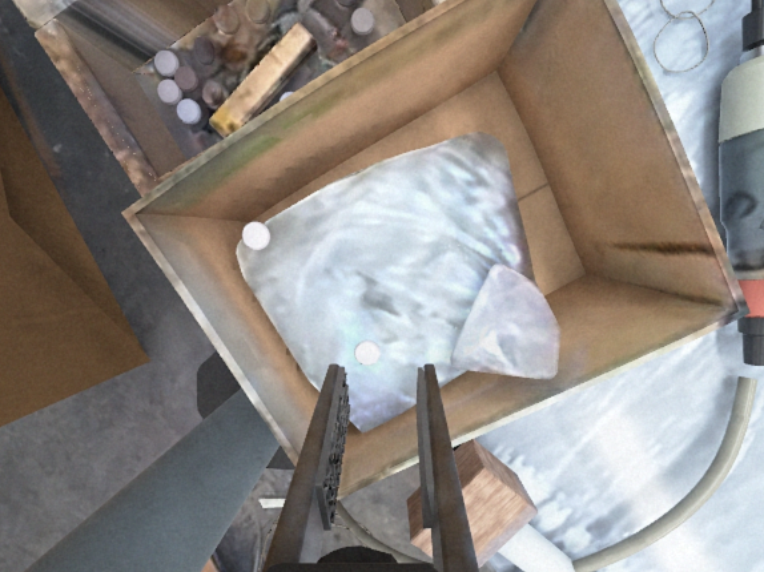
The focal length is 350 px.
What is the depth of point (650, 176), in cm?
18.3
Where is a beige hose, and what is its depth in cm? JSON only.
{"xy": [738, 435], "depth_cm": 29.9}
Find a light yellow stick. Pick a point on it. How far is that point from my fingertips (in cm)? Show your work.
Where the fingertips would meet: pixel (382, 388), depth ≈ 14.4 cm
Light yellow stick: pixel (278, 69), depth ≈ 24.2 cm
Ahead = object depth - fingertip depth = 24.2 - 14.4 = 9.8 cm
Right of the fingertips ≈ -7.5 cm
Down from the fingertips ≈ -19.9 cm
Distance = sqrt(ahead^2 + right^2 + down^2) = sqrt(9.8^2 + (-7.5)^2 + (-19.9)^2) = 23.4 cm
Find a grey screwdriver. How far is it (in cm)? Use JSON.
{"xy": [755, 168], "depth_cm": 25.5}
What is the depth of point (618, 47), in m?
0.162
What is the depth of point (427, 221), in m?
0.218
